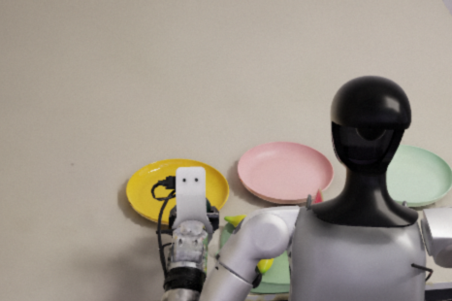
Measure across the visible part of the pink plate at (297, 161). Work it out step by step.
Actual span ≈ 19.1 cm
Edges: (237, 172), (333, 172)
Apparent span = 333 − 237 = 96 px
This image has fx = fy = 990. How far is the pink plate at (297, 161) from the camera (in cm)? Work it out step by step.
Depth = focal length × actual span / apparent span = 990 × 19.1 / 96 = 197.0 cm
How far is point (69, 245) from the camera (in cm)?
180.3
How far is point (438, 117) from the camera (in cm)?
218.1
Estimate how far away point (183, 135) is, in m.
2.089
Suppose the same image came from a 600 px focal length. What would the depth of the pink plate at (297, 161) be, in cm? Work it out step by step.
Depth = focal length × actual span / apparent span = 600 × 19.1 / 96 = 119.4 cm
